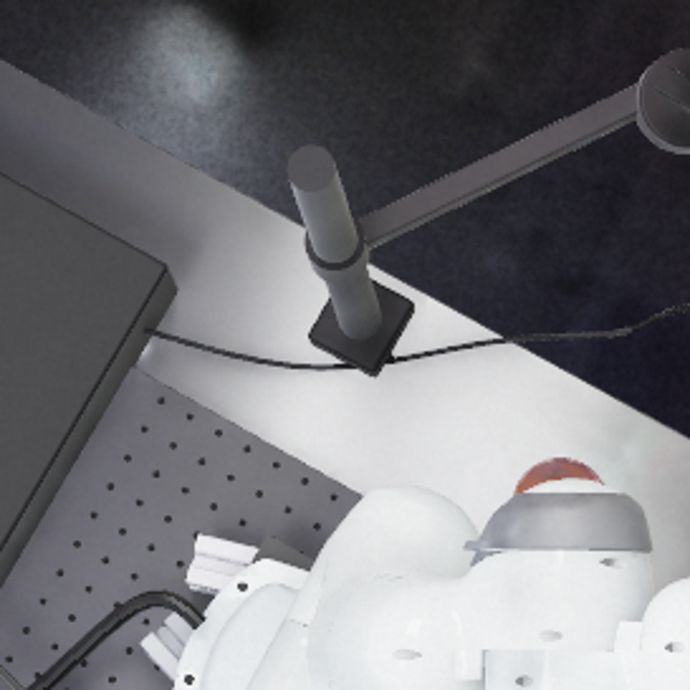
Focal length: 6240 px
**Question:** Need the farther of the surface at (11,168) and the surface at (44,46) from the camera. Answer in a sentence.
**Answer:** The surface at (44,46), it's more distant.

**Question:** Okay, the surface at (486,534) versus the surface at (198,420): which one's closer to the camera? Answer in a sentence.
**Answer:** Pretty sure it's the surface at (486,534).

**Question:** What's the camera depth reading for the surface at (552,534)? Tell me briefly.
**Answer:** 13.0 feet or so.

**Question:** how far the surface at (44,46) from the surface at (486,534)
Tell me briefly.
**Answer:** Roughly 5.5 feet.

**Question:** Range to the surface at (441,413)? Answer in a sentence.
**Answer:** The depth is 15.6 feet.

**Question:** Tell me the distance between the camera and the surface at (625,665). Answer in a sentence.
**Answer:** Its depth is about 13.0 feet.

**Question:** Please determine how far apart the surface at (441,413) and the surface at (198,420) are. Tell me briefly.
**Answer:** Straight line: 0.6 feet.

